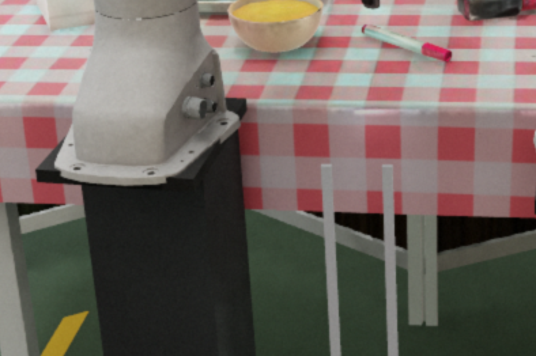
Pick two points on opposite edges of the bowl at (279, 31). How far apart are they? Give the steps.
Actual size ≈ 10.8 cm
Edge pixels: (231, 21), (319, 21)
Apparent size = 319 - 231 = 88 px
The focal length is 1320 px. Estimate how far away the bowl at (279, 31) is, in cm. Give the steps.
Distance = focal length · actual size / apparent size = 1320 · 10.8 / 88 = 162.0 cm
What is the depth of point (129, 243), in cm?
144.3
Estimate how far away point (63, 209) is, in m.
2.581
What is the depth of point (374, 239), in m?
2.372
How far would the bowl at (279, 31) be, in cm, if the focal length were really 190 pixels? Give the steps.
Distance = focal length · actual size / apparent size = 190 · 10.8 / 88 = 23.3 cm
